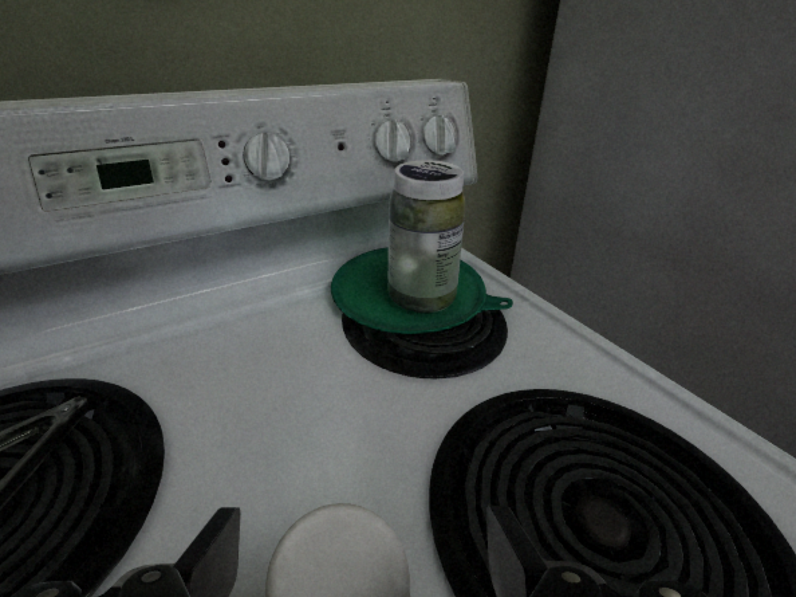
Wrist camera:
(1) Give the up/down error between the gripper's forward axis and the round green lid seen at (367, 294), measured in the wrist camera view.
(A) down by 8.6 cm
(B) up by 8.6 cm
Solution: (B) up by 8.6 cm
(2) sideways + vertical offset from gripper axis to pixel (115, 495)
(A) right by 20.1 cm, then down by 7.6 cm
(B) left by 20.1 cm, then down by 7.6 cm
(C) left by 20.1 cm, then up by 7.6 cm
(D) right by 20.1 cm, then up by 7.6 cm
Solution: (B) left by 20.1 cm, then down by 7.6 cm
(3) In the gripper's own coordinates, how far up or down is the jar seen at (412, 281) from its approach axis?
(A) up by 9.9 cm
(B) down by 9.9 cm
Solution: (A) up by 9.9 cm
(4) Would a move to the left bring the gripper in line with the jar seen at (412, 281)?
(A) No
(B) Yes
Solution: (A) No
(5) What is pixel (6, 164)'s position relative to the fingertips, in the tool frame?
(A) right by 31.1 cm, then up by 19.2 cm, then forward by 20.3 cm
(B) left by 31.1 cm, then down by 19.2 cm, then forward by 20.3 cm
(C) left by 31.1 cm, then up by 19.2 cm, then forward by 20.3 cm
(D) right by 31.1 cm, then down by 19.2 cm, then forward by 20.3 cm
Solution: (C) left by 31.1 cm, then up by 19.2 cm, then forward by 20.3 cm
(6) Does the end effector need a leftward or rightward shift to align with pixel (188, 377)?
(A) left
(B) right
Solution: (A) left
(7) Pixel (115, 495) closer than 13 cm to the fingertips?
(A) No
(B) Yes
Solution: (A) No
